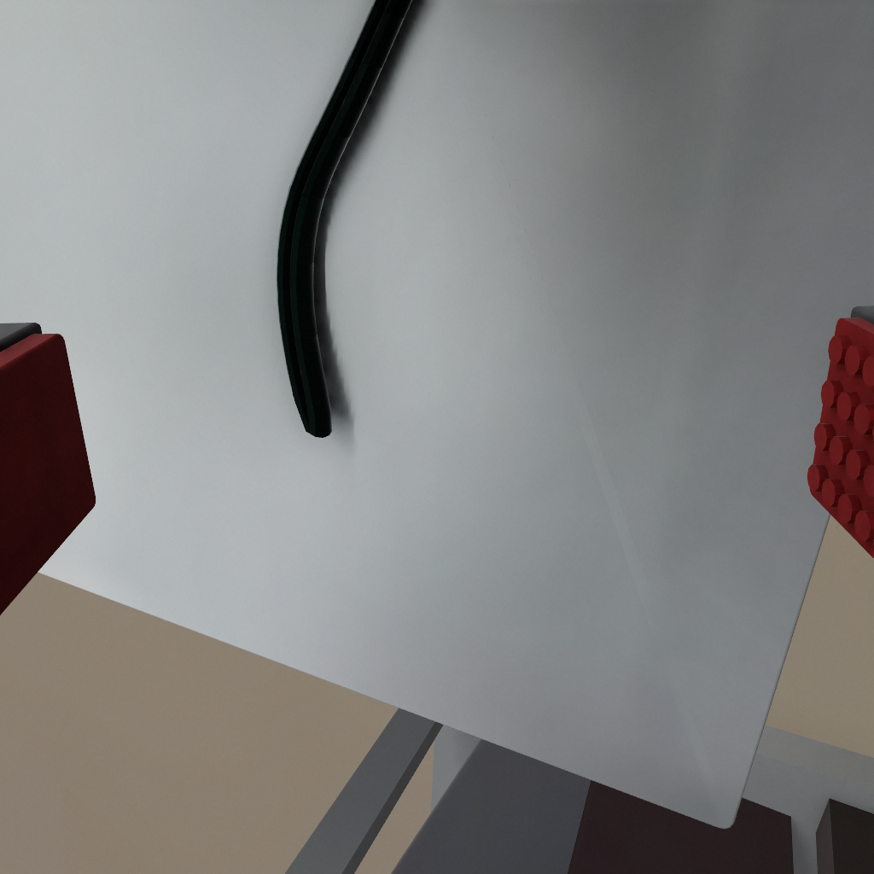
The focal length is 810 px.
- what's the in-plane offset to pixel (x=384, y=515) from the tool tip's line
A) left by 1.9 cm / up by 9.4 cm B) left by 1.9 cm / down by 9.4 cm
- B) left by 1.9 cm / down by 9.4 cm
- For alignment with pixel (x=574, y=20), what lateral step should the arm take?
A) right by 3.2 cm B) left by 3.2 cm
- A) right by 3.2 cm
- Give the along-axis distance from the fingertip plane to pixel (x=661, y=365).
A) 10.7 cm B) 21.4 cm
- A) 10.7 cm
- Can you confirm pixel (x=661, y=365) lies to the right of the end effector?
A) Yes B) No
- A) Yes
- How far in the gripper's pointing direction does pixel (x=574, y=20) lie beyond the fingertips?
A) 11.7 cm B) 5.4 cm C) 1.2 cm D) 2.5 cm
- A) 11.7 cm
- Determine the vertical component, in the gripper camera image, of pixel (x=574, y=20)'s offset from the gripper's pointing line.
A) up by 5.3 cm B) down by 5.3 cm
- A) up by 5.3 cm
- Would a 8 cm advance of the TCP along its approach vector fall short of pixel (x=384, y=515)?
A) Yes B) No
- A) Yes
